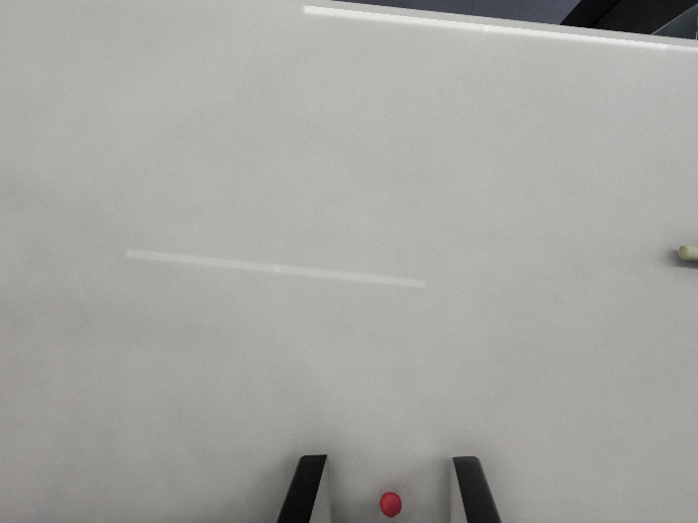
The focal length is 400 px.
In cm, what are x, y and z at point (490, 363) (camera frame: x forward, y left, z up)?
(9.6, -3.4, -2.4)

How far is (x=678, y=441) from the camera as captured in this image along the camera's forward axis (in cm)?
9.4

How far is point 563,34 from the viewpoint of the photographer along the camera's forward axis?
0.09 meters

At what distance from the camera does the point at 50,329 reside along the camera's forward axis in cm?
10.5

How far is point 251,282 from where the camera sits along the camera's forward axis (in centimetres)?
10.0

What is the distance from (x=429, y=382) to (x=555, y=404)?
0.03m

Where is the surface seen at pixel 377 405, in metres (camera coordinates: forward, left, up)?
(0.100, -0.008, -0.033)

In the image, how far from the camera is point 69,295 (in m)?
0.10

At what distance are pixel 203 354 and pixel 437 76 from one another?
0.283 ft

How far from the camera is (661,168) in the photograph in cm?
8.8

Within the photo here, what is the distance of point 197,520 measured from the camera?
106 mm

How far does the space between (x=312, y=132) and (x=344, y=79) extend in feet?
0.05

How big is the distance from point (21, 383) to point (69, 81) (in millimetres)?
72

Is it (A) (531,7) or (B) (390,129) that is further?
(A) (531,7)

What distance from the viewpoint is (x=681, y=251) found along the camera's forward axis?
8.7 cm

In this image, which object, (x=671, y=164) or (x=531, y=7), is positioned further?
(x=531, y=7)

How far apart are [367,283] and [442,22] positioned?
65mm

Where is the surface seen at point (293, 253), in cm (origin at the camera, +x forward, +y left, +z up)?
(9.8, 1.2, 0.3)

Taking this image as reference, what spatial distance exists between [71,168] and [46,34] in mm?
32

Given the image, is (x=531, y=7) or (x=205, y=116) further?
(x=531, y=7)

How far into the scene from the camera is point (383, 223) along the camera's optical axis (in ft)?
0.31
